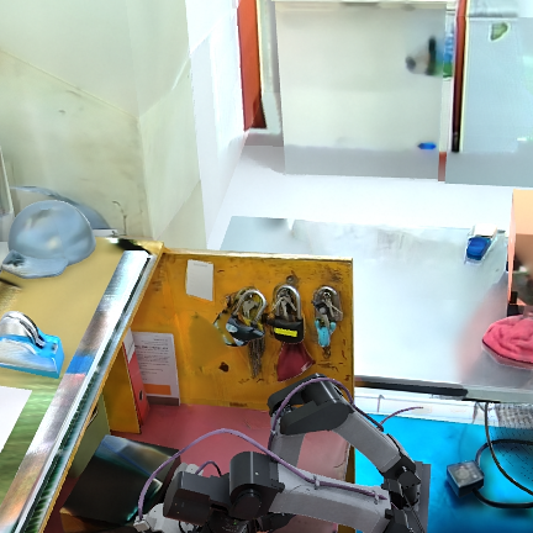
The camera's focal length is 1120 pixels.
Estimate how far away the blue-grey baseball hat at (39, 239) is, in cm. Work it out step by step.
Actual span: about 18.0 cm
Edges: (8, 239), (96, 239)
Span in pixels = 96 - 8 = 88 px
Depth = focal length * actual span / span in pixels = 1120 * 18.0 / 88 = 229.1 cm
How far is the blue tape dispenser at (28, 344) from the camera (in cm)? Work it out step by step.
Actual span: about 9.5 cm
Edges: (22, 371), (33, 322)
Span in pixels = sqrt((33 - 22)^2 + (371 - 322)^2) = 50 px
Depth = focal length * actual span / span in pixels = 1120 * 9.5 / 50 = 212.8 cm
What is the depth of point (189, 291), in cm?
240.8
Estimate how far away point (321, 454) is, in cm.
244.0
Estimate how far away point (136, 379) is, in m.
2.504
